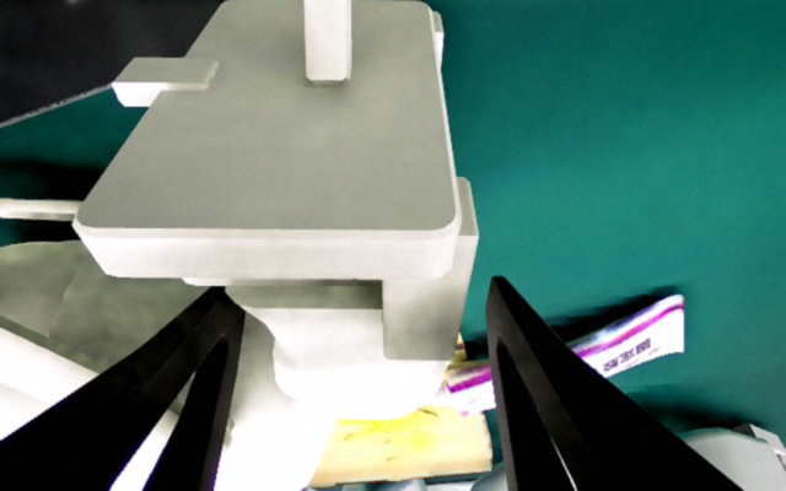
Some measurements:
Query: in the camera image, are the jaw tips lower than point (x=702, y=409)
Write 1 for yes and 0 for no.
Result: 0.
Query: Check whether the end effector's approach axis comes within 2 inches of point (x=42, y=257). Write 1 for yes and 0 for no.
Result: 0
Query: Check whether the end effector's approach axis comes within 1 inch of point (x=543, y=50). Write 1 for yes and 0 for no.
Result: 0
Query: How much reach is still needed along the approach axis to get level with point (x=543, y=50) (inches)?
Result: 2.6 inches along the approach axis.
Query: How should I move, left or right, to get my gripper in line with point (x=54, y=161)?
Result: Left for point (x=54, y=161).
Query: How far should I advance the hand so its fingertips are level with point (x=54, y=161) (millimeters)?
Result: Close to 68 millimeters.
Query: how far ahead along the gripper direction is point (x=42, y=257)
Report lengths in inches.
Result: Roughly 1.2 inches.
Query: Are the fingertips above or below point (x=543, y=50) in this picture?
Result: In the picture, the fingertips are below point (x=543, y=50).
